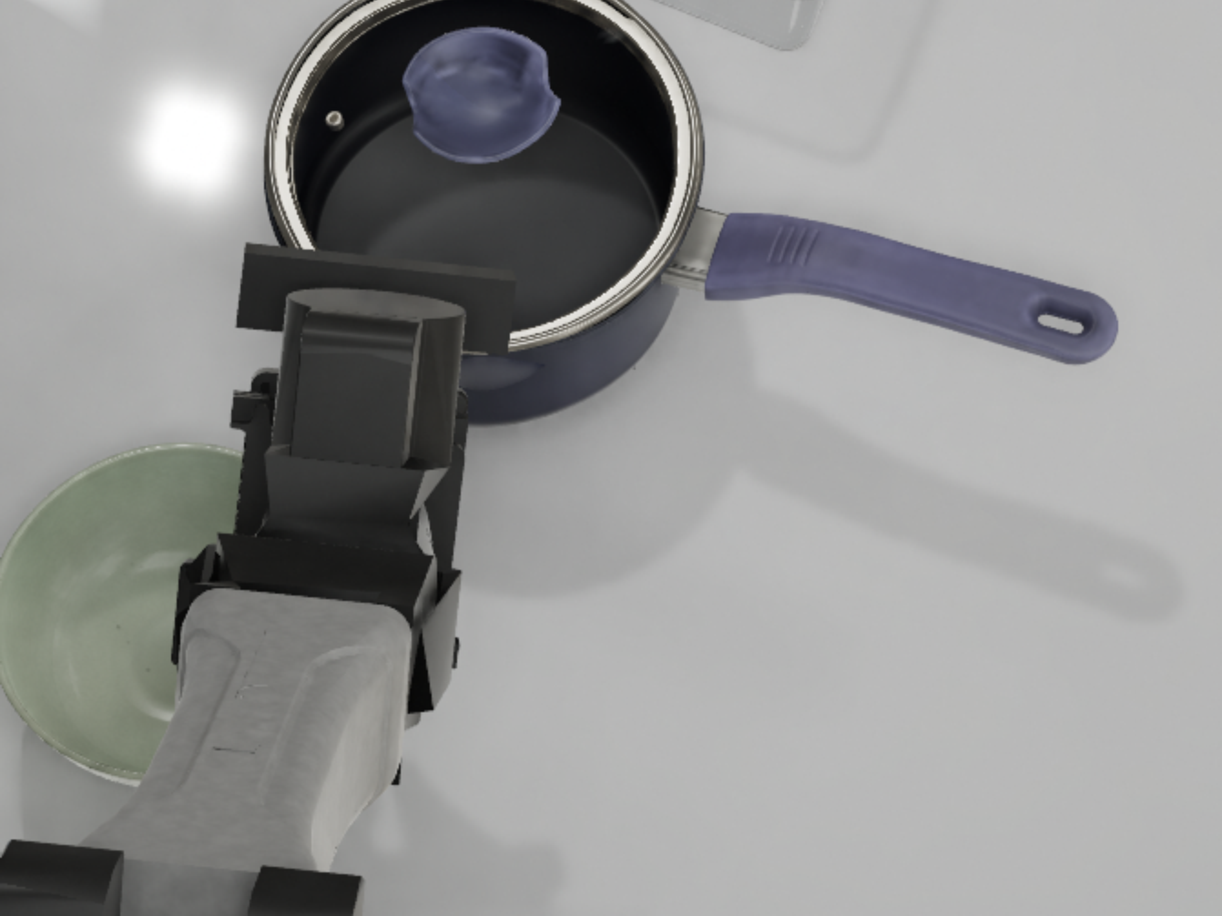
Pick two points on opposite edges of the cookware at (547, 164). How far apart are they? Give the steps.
True size ≈ 16.6 cm
Opposite edges: (300, 48), (686, 230)
Size in the image = √((686 − 300)² + (230 − 48)²) = 427 px
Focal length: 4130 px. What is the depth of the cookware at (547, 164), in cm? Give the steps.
Depth = focal length × true size / size in the image = 4130 × 16.6 / 427 = 160.6 cm
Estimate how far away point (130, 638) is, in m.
1.550
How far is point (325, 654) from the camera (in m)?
1.174
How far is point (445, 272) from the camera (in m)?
1.377
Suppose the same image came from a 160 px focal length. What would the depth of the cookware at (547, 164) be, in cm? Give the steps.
Depth = focal length × true size / size in the image = 160 × 16.6 / 427 = 6.2 cm
